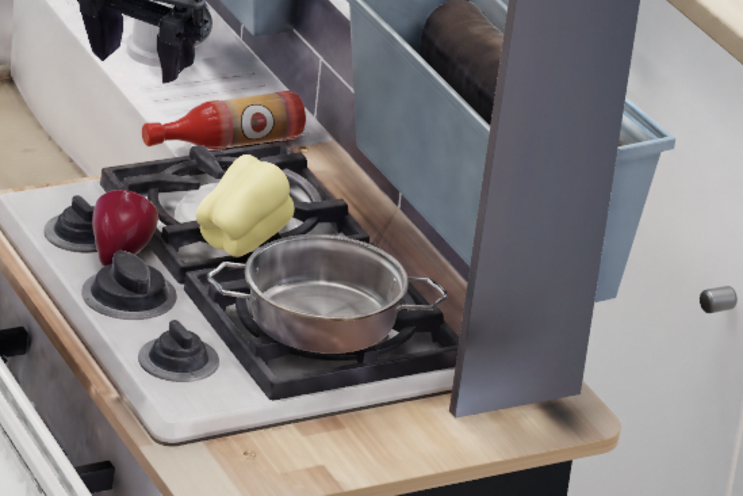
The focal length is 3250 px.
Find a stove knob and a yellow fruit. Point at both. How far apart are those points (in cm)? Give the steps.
Stove knob: pixel (140, 293), depth ≈ 200.1 cm
Yellow fruit: pixel (263, 203), depth ≈ 203.2 cm
Offset across the image ≈ 9.3 cm
Depth offset = 203.2 - 200.1 = 3.1 cm
Total distance = √(offset across the image² + depth offset²) = √(9.3² + 3.1²) = 9.8 cm
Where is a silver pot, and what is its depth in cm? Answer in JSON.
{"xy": [332, 309], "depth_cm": 198.6}
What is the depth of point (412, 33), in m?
2.119
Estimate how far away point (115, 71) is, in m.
2.308
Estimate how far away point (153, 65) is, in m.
2.319
